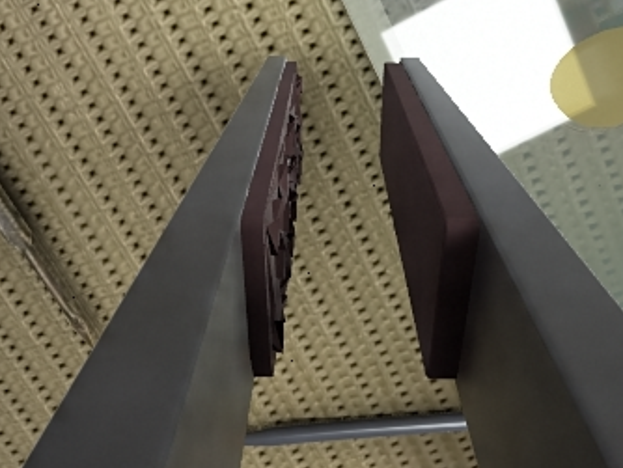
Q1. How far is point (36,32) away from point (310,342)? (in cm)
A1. 11.3 centimetres.

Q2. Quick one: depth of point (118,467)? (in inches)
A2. 1.0 inches.

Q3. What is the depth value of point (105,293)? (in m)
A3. 0.154 metres.

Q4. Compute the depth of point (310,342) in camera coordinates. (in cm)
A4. 15.8 centimetres.

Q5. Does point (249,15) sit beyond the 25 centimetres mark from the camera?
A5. Nope.

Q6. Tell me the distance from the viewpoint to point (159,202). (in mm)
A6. 143 millimetres.

